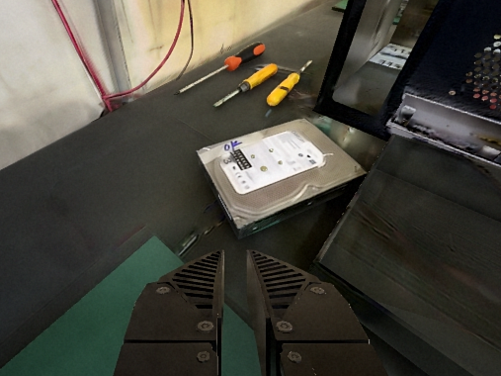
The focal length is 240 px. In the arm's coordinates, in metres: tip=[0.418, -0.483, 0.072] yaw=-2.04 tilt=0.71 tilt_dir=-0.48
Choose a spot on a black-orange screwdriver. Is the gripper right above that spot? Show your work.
Black-orange screwdriver: pixel (254, 48)
Where the gripper would land: (232, 303)
Error right in the image: about 0.046 m
Error up in the image: about 0.406 m
Image right, in the arm's axes = (cos(yaw), sin(yaw)) = (cos(-2.04), sin(-2.04)) = (-0.452, -0.892)
Image up, in the arm's axes = (-sin(yaw), cos(yaw)) = (0.892, -0.452)
Move = error right * image right + error up * image up = 0.046 * (-0.452, -0.892) + 0.406 * (0.892, -0.452) = (0.341, -0.225) m
Target = tip + move = (0.418, -0.483) + (0.341, -0.225) = (0.759, -0.708) m
Length of the move = sqrt(0.341^2 + (-0.225)^2) = 0.409 m
Lined up (within 0.02 m)? 0.409 >= 0.02, so no
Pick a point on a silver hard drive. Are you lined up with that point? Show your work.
Silver hard drive: pixel (269, 205)
Where the gripper would land: (232, 303)
Error right in the image: about 0.032 m
Error up in the image: about 0.068 m
Image right, in the arm's axes = (cos(yaw), sin(yaw)) = (cos(-2.04), sin(-2.04)) = (-0.452, -0.892)
Image up, in the arm's axes = (-sin(yaw), cos(yaw)) = (0.892, -0.452)
Move = error right * image right + error up * image up = 0.032 * (-0.452, -0.892) + 0.068 * (0.892, -0.452) = (0.046, -0.059) m
Target = tip + move = (0.418, -0.483) + (0.046, -0.059) = (0.464, -0.542) m
Length of the move = sqrt(0.046^2 + (-0.059)^2) = 0.075 m
Lined up (within 0.02 m)? 0.075 >= 0.02, so no
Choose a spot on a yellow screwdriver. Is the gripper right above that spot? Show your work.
Yellow screwdriver: pixel (267, 71)
Where the gripper would land: (232, 303)
Error right in the image: about 0.063 m
Error up in the image: about 0.332 m
Image right, in the arm's axes = (cos(yaw), sin(yaw)) = (cos(-2.04), sin(-2.04)) = (-0.452, -0.892)
Image up, in the arm's axes = (-sin(yaw), cos(yaw)) = (0.892, -0.452)
Move = error right * image right + error up * image up = 0.063 * (-0.452, -0.892) + 0.332 * (0.892, -0.452) = (0.268, -0.206) m
Target = tip + move = (0.418, -0.483) + (0.268, -0.206) = (0.686, -0.689) m
Length of the move = sqrt(0.268^2 + (-0.206)^2) = 0.338 m
Lined up (within 0.02 m)? 0.338 >= 0.02, so no
